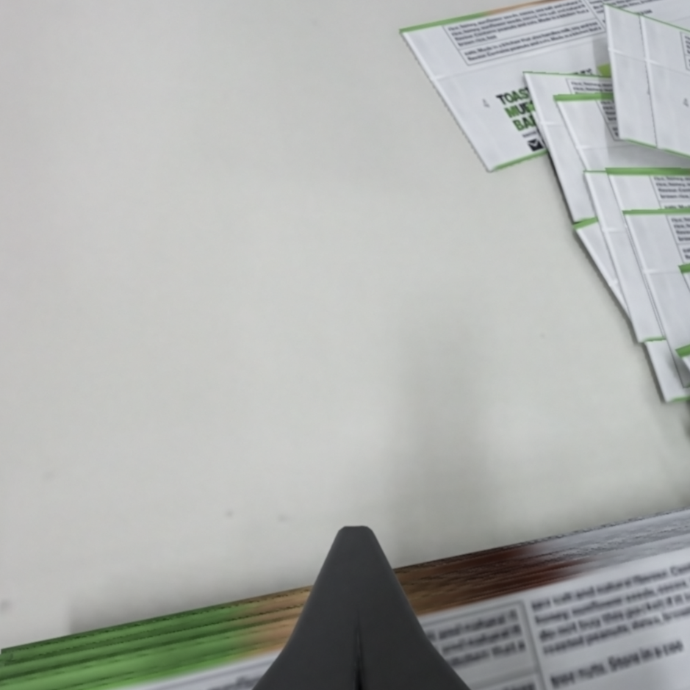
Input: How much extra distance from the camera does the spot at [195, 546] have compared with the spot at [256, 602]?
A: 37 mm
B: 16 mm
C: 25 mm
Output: A
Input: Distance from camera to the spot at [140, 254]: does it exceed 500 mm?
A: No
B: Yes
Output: A
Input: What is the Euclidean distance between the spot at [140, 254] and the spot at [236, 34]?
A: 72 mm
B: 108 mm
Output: B
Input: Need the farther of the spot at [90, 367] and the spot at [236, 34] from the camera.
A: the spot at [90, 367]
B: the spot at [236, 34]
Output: B
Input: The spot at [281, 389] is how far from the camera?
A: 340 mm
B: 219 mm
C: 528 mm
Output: B
